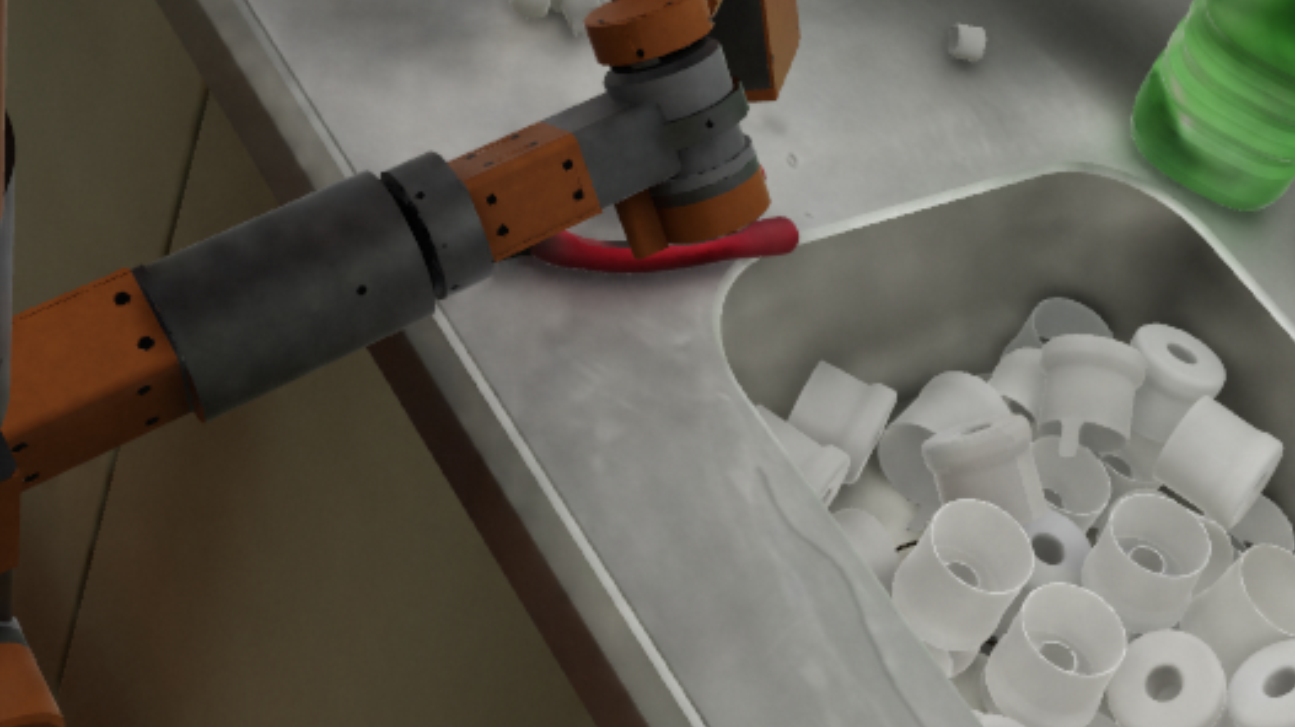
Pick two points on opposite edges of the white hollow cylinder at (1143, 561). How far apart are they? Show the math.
Actual span ≈ 5.2 cm
Edges: (1100, 537), (1192, 589)
Span in the image = √((1192 − 1100)² + (589 − 537)²) = 106 px
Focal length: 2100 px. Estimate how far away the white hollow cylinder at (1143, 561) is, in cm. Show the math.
Depth = focal length × actual span ÷ span in the image = 2100 × 5.2 ÷ 106 = 103.0 cm
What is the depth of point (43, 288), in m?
1.463
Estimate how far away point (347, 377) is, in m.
1.143
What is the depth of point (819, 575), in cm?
91.5
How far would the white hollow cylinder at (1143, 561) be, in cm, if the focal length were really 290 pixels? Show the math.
Depth = focal length × actual span ÷ span in the image = 290 × 5.2 ÷ 106 = 14.2 cm
